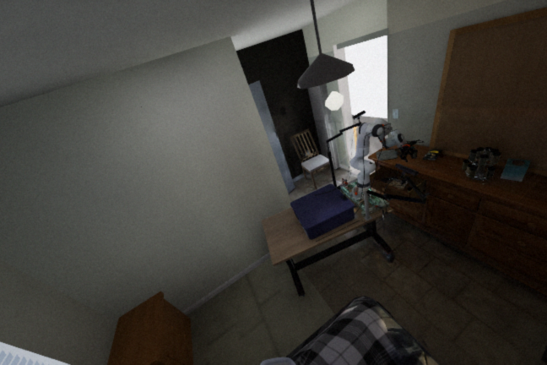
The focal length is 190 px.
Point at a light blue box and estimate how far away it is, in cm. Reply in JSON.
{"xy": [511, 168], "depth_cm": 146.3}
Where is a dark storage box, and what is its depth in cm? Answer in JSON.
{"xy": [330, 211], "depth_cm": 171.7}
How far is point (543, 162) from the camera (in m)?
1.42
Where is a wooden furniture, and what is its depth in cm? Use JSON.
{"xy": [544, 250], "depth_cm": 138.2}
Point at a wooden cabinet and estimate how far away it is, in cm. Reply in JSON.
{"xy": [435, 215], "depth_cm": 202.4}
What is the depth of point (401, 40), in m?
1.91
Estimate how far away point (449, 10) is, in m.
1.52
